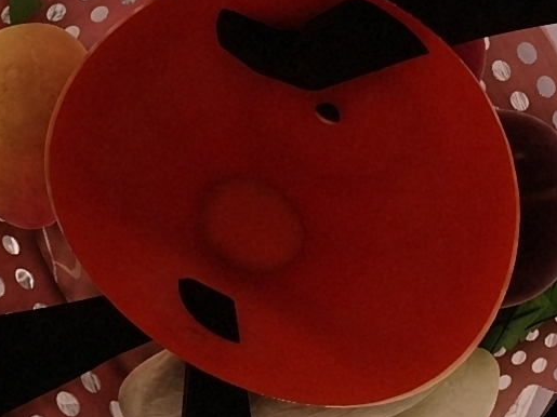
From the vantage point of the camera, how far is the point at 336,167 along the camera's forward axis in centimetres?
7.4

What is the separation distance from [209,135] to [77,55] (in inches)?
2.02

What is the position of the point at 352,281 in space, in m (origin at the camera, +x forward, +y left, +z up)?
(0.071, -0.023, -0.022)

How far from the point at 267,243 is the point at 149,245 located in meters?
0.040

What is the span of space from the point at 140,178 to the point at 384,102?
64 millimetres

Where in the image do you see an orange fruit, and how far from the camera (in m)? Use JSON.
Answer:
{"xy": [415, 204], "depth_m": 0.052}

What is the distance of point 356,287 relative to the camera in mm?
68

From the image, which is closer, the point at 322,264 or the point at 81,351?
the point at 81,351

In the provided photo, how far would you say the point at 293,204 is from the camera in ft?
0.281

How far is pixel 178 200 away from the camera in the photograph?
0.247 feet

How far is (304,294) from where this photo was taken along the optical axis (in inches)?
3.03

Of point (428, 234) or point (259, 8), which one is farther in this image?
point (428, 234)

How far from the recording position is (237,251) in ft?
0.272

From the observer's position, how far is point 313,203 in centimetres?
8.3

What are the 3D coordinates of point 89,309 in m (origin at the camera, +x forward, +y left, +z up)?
(0.034, 0.036, -0.020)

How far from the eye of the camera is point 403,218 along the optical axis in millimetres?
57

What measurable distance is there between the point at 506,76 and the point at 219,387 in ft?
1.019

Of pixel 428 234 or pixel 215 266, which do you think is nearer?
pixel 428 234
